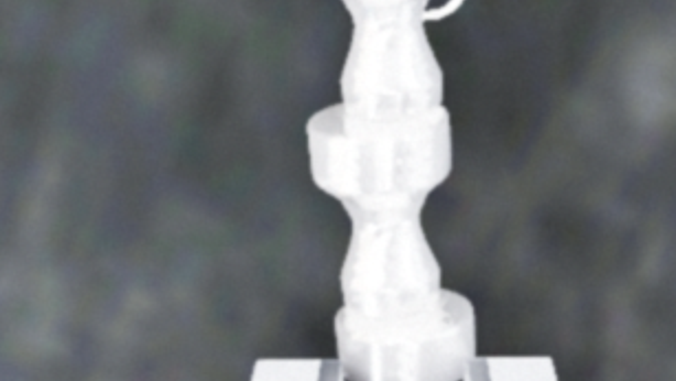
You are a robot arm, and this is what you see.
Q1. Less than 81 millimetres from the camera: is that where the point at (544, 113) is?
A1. no

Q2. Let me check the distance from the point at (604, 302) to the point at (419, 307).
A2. 32 millimetres

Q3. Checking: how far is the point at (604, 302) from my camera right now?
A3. 178 millimetres

